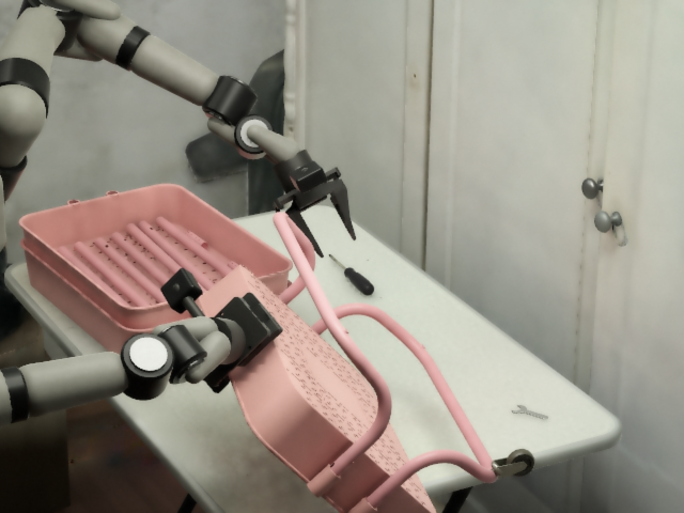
Question: Please verify whether the lens is less than 1 metre from the black handled screwdriver at column 366, row 285.
A: Yes B: No
Answer: B: No

Question: Between the pink tray at column 47, row 275 and pixel column 261, row 373, what's closest to the camera?
A: pixel column 261, row 373 B: the pink tray at column 47, row 275
Answer: A: pixel column 261, row 373

Question: Out of pixel column 374, row 496 and pixel column 202, row 135, which one is the farther away?
A: pixel column 374, row 496 B: pixel column 202, row 135
Answer: B: pixel column 202, row 135

Question: What's the z-distance of pixel column 283, row 82 from the camera?
A: 4.18 metres B: 8.79 metres
Answer: A: 4.18 metres

